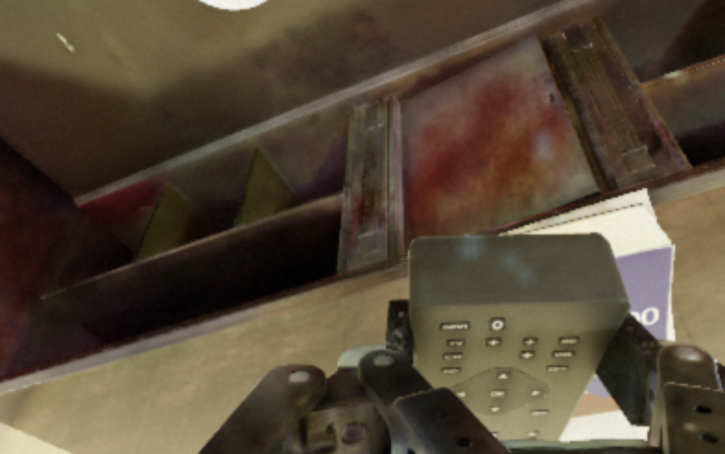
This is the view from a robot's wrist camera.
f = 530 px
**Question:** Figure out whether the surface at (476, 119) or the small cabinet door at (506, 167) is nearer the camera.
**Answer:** The small cabinet door at (506, 167).

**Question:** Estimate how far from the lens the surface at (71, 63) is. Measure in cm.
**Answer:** 54.9 centimetres.

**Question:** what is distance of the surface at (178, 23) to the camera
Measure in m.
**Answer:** 0.514 metres.

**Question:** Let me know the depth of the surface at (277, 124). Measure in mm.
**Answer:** 580 millimetres.

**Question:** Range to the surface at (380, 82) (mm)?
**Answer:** 539 millimetres.

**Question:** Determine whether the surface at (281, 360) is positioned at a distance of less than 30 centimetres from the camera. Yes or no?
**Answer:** No.

